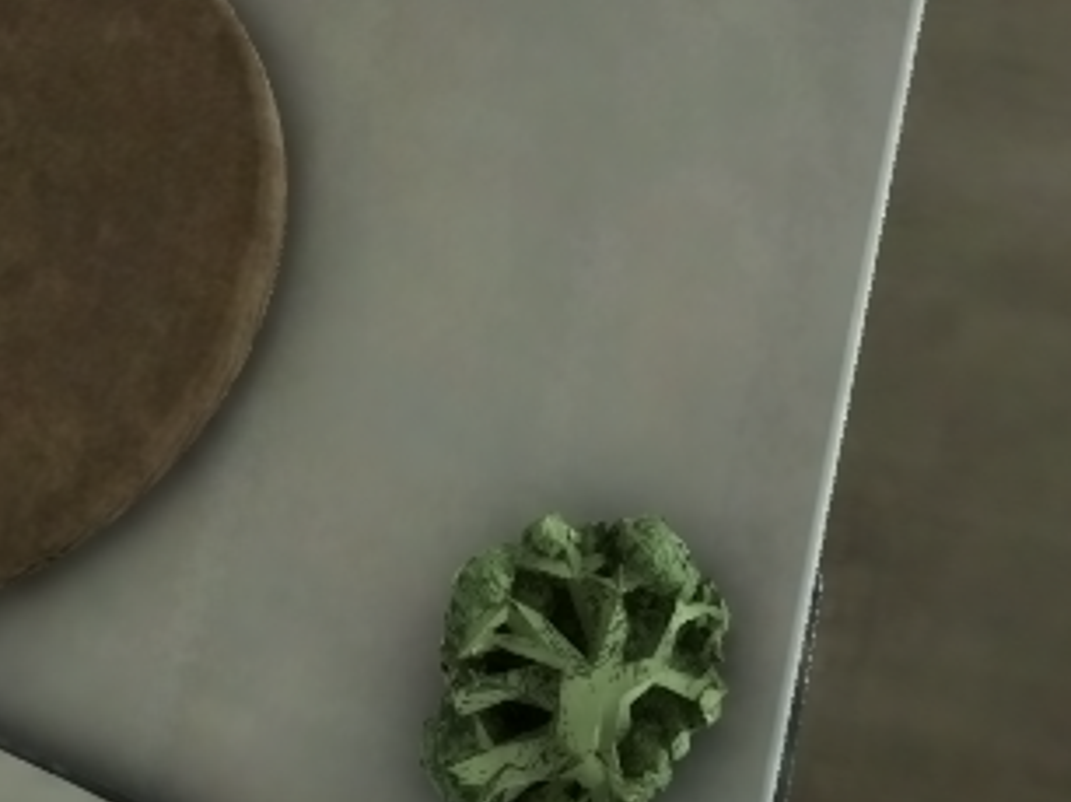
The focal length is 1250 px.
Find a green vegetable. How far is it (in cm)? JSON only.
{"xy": [540, 649], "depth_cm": 22.3}
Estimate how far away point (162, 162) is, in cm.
28.3
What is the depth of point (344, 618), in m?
0.263
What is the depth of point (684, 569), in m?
0.228
